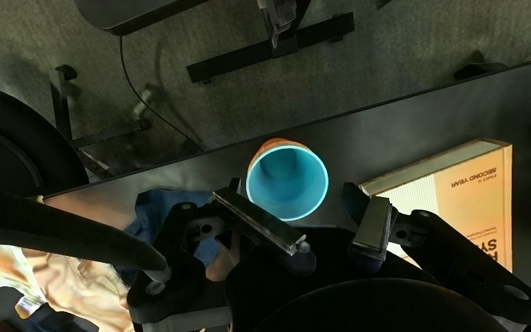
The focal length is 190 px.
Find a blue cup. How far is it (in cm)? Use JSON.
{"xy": [275, 190], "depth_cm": 23.2}
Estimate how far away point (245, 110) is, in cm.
94.9
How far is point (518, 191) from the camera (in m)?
0.308
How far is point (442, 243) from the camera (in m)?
0.092
